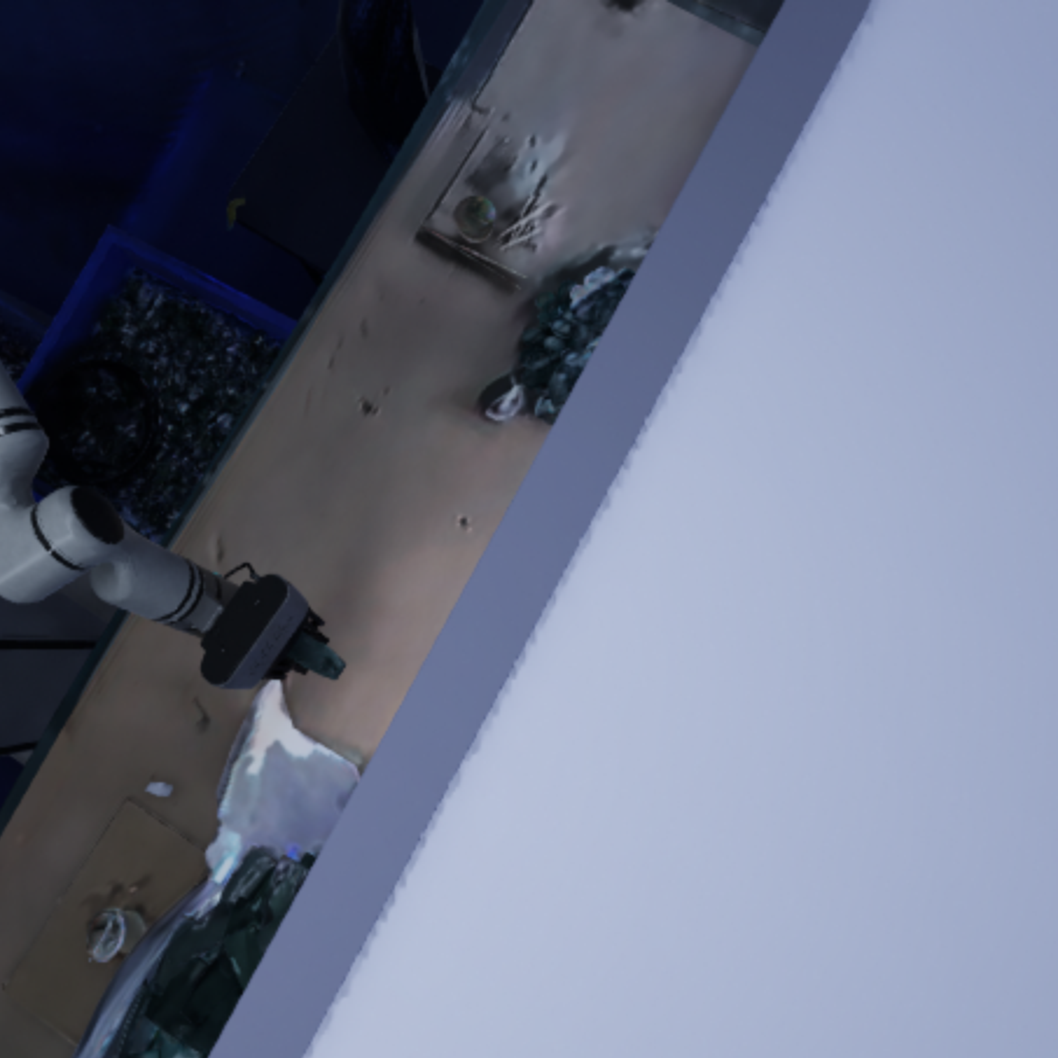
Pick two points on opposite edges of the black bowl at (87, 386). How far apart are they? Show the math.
Physical size ~ 19.5 cm
Opposite edges: (96, 359), (96, 485)
Apparent size = 485 - 359 = 126 px
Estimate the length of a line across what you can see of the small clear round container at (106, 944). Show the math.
Physical size ~ 5.9 cm
Opposite edges: (93, 959), (118, 908)
Apparent size = sqrt((118 - 93)**2 + (959 - 908)**2) = 57 px
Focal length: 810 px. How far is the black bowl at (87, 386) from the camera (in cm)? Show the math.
Depth = focal length * physical size / apparent size = 810 * 19.5 / 126 = 125.4 cm
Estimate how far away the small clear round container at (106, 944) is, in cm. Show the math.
Depth = focal length * physical size / apparent size = 810 * 5.9 / 57 = 83.8 cm
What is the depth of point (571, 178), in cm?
95.5
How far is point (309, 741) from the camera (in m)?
0.91
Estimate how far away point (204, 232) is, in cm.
184.3
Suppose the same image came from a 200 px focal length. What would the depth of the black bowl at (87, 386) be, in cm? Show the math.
Depth = focal length * physical size / apparent size = 200 * 19.5 / 126 = 31.0 cm
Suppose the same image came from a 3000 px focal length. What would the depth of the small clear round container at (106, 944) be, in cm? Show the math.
Depth = focal length * physical size / apparent size = 3000 * 5.9 / 57 = 310.5 cm
